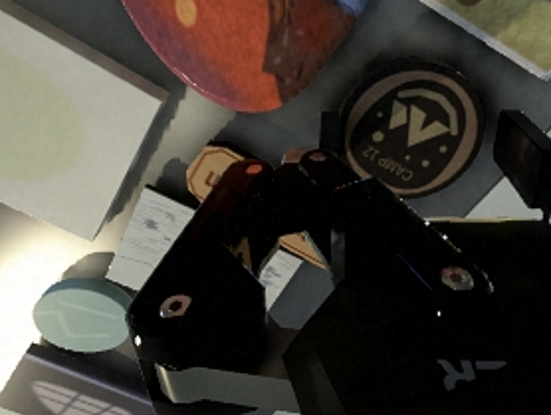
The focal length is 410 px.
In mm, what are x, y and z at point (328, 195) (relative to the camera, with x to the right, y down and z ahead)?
(15, -5, 103)

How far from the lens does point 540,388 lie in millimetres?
39

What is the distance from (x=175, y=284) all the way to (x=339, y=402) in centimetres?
3.6

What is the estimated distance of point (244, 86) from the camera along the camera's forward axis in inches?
5.87

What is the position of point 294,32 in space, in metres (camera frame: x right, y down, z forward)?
(0.008, -0.063, 0.134)

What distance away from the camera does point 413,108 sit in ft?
0.489

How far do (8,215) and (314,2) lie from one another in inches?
7.43

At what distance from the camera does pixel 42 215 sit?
0.671 feet

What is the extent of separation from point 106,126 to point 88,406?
0.199 metres

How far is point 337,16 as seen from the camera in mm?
129

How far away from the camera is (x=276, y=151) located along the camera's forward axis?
0.179 metres

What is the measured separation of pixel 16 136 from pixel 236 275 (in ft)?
0.474

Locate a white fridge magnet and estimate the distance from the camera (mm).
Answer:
(40,145), 181 mm

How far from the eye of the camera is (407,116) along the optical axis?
15.1cm

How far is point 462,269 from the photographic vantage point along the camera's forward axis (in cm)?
7.3
